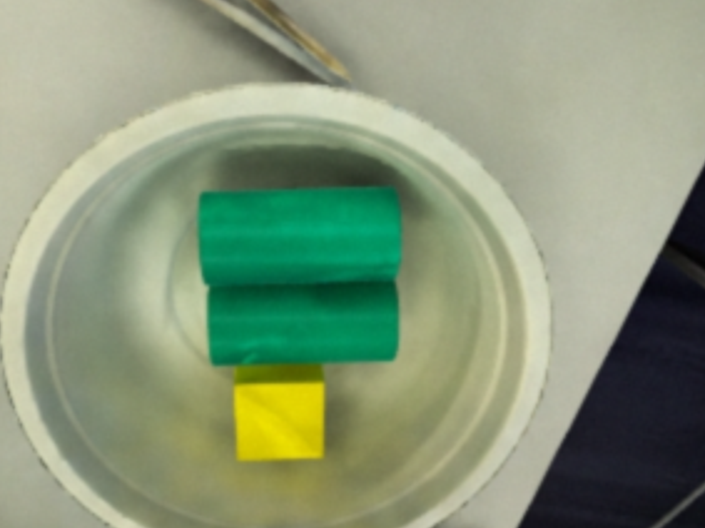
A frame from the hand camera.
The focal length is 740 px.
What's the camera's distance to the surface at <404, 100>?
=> approximately 9.5 inches
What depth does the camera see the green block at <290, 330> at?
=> approximately 8.9 inches
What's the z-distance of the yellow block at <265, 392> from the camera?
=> approximately 9.1 inches
